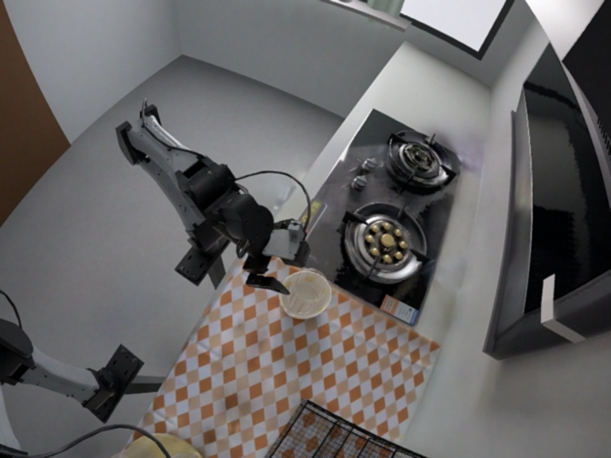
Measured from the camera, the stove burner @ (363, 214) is 0.91 m away.
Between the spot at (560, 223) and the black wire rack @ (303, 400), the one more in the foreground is the spot at (560, 223).
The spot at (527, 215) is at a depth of 0.54 m.
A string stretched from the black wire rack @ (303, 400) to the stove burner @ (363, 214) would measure 0.55 m.
